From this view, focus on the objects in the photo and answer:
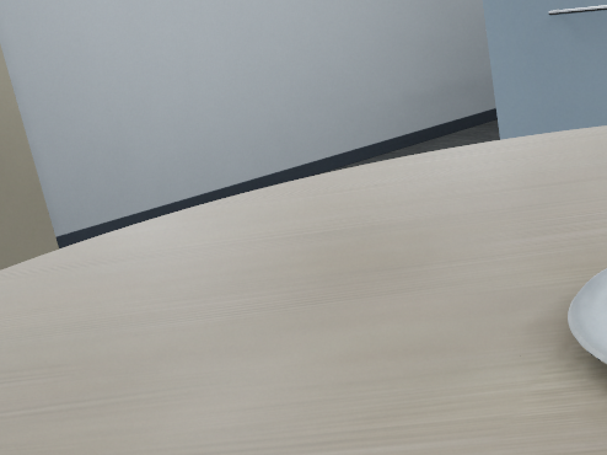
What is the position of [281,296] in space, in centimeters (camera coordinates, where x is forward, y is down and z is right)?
(46.3, 3.8, -1.1)

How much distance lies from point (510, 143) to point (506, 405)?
48.1 cm

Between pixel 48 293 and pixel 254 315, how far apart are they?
0.581 feet

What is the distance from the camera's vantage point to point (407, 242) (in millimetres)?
514

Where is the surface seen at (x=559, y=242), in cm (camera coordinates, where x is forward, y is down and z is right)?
(45.8, 0.9, 14.2)

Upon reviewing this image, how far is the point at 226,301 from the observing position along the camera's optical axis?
47.4 centimetres

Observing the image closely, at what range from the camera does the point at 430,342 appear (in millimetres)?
365

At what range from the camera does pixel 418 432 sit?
294 millimetres

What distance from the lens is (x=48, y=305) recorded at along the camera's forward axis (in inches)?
20.98

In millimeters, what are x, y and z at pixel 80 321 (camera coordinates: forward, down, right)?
(491, 52, -122)

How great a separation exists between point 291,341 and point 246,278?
11.4 cm

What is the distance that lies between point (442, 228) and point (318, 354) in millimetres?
181

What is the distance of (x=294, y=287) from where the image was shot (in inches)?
18.70

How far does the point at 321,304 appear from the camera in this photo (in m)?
0.440

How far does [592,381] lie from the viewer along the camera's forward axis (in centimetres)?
30.1

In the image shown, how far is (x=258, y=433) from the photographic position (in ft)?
1.047
